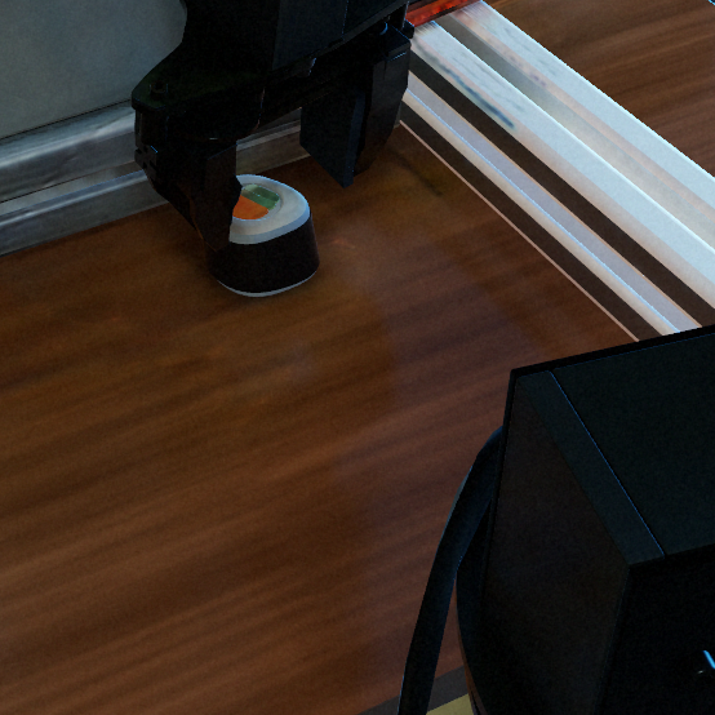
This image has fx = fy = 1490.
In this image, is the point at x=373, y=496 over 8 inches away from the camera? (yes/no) Yes
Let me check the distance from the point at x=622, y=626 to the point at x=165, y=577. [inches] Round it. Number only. 10
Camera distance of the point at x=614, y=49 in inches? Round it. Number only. 23
